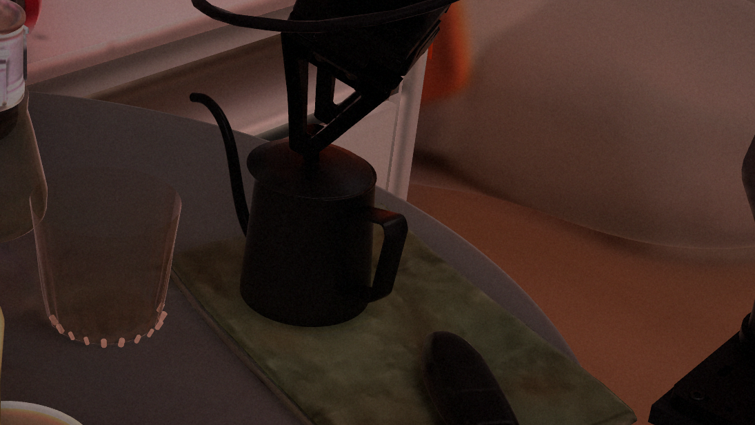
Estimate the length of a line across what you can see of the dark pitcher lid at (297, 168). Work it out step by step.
Physical size ≈ 7.4 cm
Edge pixels: (246, 163), (372, 177)
Apparent size = √((372 − 246)² + (177 − 163)²) = 127 px
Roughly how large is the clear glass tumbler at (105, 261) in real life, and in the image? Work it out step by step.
Physical size ≈ 11.0 cm
Edge pixels: (105, 167), (105, 347)
Apparent size = 347 − 167 = 180 px
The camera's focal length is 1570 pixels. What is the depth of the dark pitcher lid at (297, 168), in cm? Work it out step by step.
Distance from the camera = focal length × physical size ÷ apparent size = 1570 × 7.4 ÷ 127 = 91.5 cm
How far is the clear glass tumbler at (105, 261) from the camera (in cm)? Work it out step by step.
Distance from the camera = focal length × physical size ÷ apparent size = 1570 × 11.0 ÷ 180 = 95.9 cm
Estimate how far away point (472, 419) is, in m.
0.838
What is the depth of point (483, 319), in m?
0.968
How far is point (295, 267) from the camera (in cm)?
91.5
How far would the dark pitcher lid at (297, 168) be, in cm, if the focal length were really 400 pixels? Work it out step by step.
Distance from the camera = focal length × physical size ÷ apparent size = 400 × 7.4 ÷ 127 = 23.3 cm
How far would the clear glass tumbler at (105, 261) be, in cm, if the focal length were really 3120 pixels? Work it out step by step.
Distance from the camera = focal length × physical size ÷ apparent size = 3120 × 11.0 ÷ 180 = 190.7 cm
